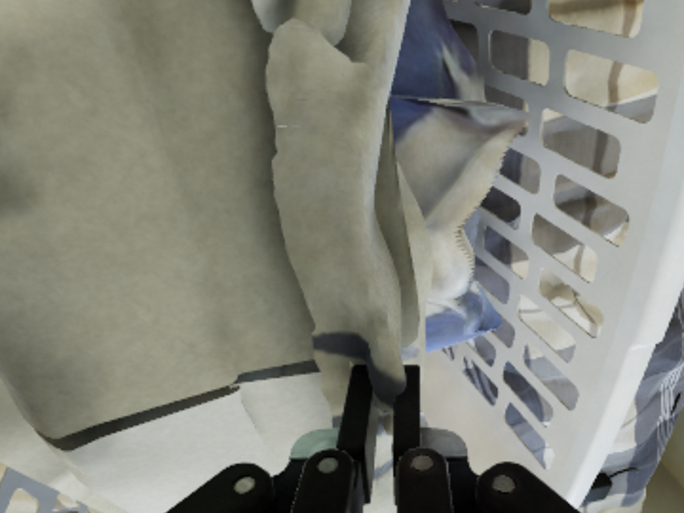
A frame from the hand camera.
What's the as-the-crow-flies distance from the spot at x=390, y=322 to the spot at x=130, y=418?
Options: 58 millimeters | 95 millimeters

95 millimeters

i need the depth for the spot at x=249, y=37
Options: 146 millimeters | 51 millimeters | 86 millimeters | 30 millimeters

146 millimeters

What's the distance to the spot at x=171, y=151 from the camera position?
Options: 148 millimeters | 321 millimeters

148 millimeters

Would you say the spot at x=390, y=322 is behind the spot at x=677, y=456, depth-wise, from the camera's view?
Options: Yes | No

No

